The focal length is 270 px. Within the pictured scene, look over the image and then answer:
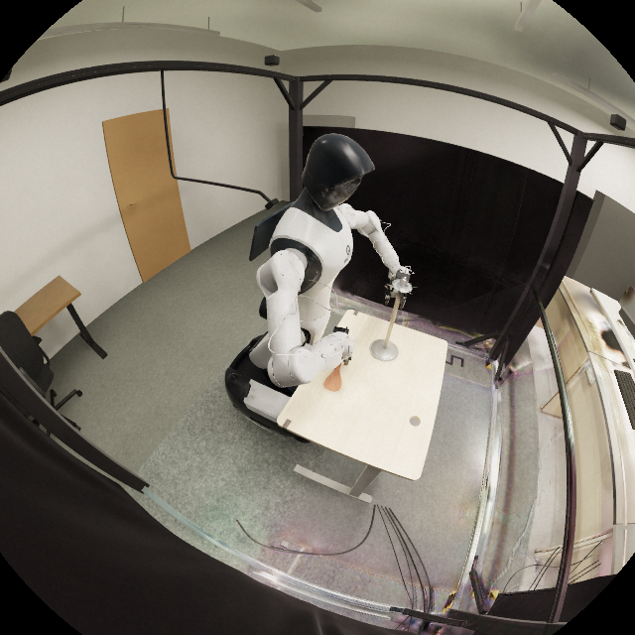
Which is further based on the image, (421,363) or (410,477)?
(421,363)

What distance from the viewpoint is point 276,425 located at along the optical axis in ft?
4.736

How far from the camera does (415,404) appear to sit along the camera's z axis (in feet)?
3.584

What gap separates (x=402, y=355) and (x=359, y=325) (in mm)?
287

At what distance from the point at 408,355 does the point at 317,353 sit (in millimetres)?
666

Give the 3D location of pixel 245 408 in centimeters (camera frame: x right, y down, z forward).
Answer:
(-42.0, 53.0, 149.2)

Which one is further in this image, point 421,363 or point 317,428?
point 421,363

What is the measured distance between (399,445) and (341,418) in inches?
10.21

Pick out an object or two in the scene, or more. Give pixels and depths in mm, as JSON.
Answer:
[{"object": "silver metal utensil stand", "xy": [377, 346], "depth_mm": 1324}]

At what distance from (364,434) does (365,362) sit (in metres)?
0.370

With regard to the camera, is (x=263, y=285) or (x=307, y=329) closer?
(x=263, y=285)

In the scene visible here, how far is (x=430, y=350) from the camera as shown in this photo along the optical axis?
132.9 centimetres

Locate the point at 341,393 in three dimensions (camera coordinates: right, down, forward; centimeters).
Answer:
(10.4, 32.6, 113.6)

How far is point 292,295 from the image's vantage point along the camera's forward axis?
766mm

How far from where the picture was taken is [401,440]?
3.177ft

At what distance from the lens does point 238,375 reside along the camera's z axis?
155.8cm

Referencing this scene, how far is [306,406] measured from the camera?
1.084 m

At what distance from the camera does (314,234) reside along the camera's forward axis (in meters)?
0.837
